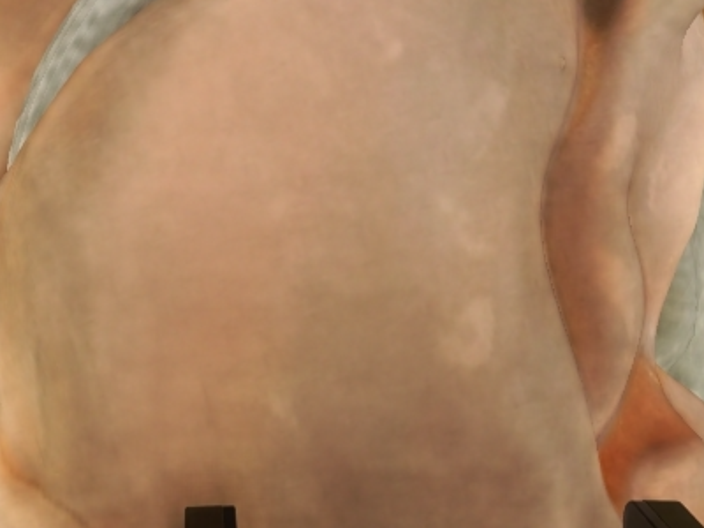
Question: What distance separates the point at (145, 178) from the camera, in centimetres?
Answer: 16.3 centimetres.

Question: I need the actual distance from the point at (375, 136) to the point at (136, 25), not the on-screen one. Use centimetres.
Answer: 3.8 centimetres.

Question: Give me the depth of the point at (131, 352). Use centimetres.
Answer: 16.7 centimetres.

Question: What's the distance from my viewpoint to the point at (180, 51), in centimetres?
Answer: 16.2 centimetres.

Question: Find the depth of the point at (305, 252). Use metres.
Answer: 0.168 metres.

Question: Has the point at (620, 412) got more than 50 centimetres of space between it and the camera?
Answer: No.

